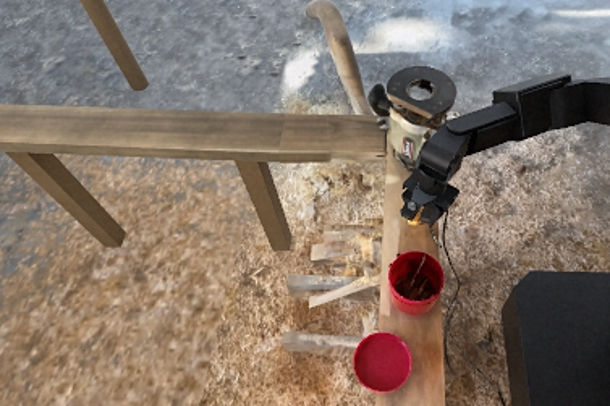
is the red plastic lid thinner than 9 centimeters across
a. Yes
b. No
b
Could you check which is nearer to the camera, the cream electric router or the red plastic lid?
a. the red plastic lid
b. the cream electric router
a
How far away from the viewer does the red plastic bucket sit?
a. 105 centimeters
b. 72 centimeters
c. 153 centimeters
a
